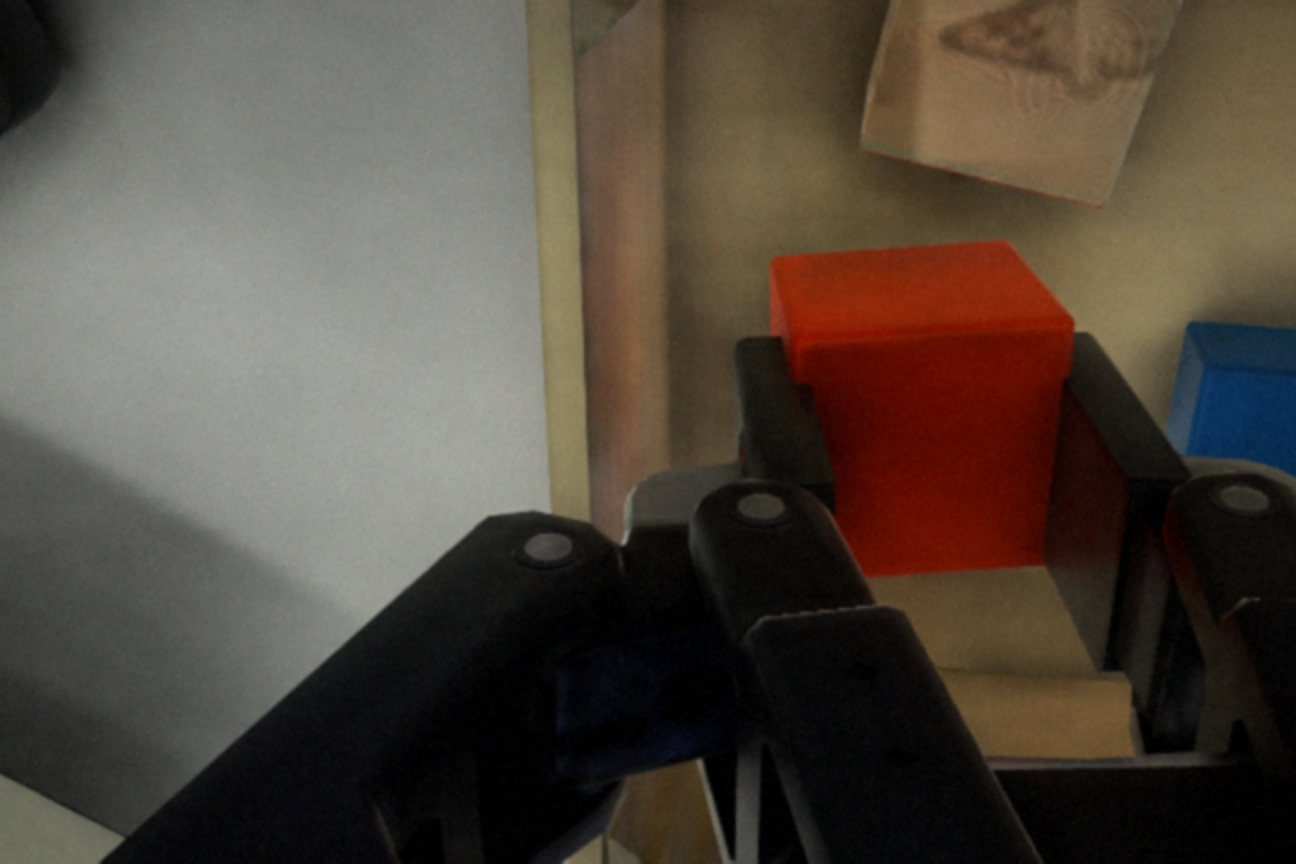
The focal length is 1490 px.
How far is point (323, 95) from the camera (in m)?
0.214
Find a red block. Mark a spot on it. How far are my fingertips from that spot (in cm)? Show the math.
Where the fingertips would meet: pixel (906, 408), depth ≈ 17.3 cm
Red block: pixel (905, 343), depth ≈ 15.3 cm
Forward = object depth - fingertip depth = 15.3 - 17.3 = -2.0 cm
Right of the fingertips ≈ -0.4 cm
Down from the fingertips ≈ -0.6 cm
Distance = √(forward² + right² + down²) = √((-2.0)² + (-0.4)² + (-0.6)²) = 2.1 cm
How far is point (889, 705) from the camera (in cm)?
9.5
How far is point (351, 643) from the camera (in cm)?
11.0
